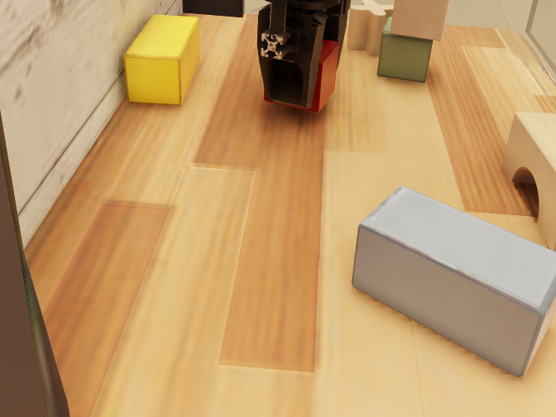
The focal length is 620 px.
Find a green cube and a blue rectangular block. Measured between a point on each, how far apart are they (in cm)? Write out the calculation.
Green cube: at (397, 64), depth ≈ 36.0 cm
Blue rectangular block: at (443, 255), depth ≈ 19.0 cm
Difference across the image ≈ 7.5 cm
Depth difference = 36.0 - 19.0 = 17.0 cm
Distance = √(difference across the image² + depth difference²) = √(7.5² + 17.0²) = 18.6 cm
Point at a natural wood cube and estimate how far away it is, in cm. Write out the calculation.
Pixel: (412, 3)
Edges: (394, 1), (448, 9)
Size in the image = √((448 - 394)² + (9 - 1)²) = 55 px
Physical size ≈ 2.9 cm
Depth = focal length × physical size / size in the image = 620 × 2.9 / 55 = 32.7 cm
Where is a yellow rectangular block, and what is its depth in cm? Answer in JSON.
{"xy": [171, 70], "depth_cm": 31.3}
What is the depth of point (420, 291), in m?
0.196
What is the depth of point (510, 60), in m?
0.400
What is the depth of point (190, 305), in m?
0.205
